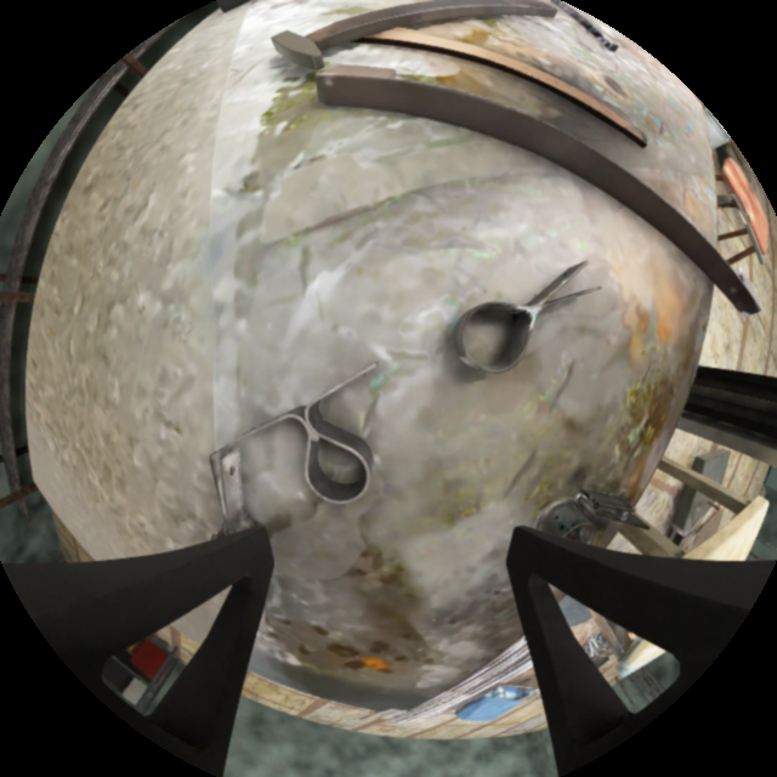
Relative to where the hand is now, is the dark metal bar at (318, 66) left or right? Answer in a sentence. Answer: The dark metal bar at (318, 66) lies to the gripper's left.
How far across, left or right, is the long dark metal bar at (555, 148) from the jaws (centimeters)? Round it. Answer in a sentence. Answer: In the left-right direction, the long dark metal bar at (555, 148) is displaced from the claw by 11 cm to the right.
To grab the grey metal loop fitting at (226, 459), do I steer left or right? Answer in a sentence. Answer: To center on the grey metal loop fitting at (226, 459), the arm must translate left.
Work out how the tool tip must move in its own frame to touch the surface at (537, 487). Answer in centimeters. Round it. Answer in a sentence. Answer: Using the gripper's own axes, the move from the fingertips to the surface at (537, 487) is 10 cm to the right, 4 cm down and 10 cm forward.
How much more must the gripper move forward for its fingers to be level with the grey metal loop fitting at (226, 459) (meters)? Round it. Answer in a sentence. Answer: Along the gripper's pointing direction, the grey metal loop fitting at (226, 459) lies ahead of the fingertips by 0.09 m.
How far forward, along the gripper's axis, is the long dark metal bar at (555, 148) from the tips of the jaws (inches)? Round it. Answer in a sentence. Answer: To be level with the long dark metal bar at (555, 148), the gripper must still advance 4 in.
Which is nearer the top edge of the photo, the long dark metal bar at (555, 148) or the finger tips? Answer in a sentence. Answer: The long dark metal bar at (555, 148) is closer to the top edge than the finger tips.
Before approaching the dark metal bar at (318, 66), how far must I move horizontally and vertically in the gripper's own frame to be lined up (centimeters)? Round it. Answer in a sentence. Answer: The alignment correction needed for the dark metal bar at (318, 66) in the gripper's own frame is 5 cm to the left and 28 cm up.
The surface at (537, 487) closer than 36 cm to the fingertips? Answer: Yep.
